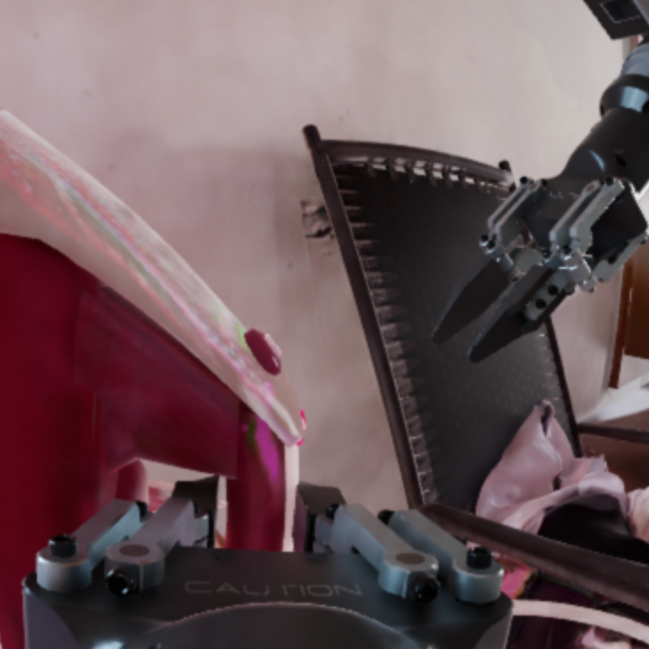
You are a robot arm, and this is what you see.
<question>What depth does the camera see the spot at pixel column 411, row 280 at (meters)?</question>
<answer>about 0.803 m</answer>
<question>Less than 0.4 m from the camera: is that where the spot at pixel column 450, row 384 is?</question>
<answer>no</answer>
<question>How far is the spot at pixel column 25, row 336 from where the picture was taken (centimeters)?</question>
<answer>about 15.3 cm</answer>
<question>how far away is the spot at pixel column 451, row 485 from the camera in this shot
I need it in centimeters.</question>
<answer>about 76.0 cm</answer>
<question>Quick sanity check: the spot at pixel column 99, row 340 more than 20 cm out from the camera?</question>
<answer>no</answer>
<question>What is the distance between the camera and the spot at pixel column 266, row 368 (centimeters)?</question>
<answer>about 18.3 cm</answer>
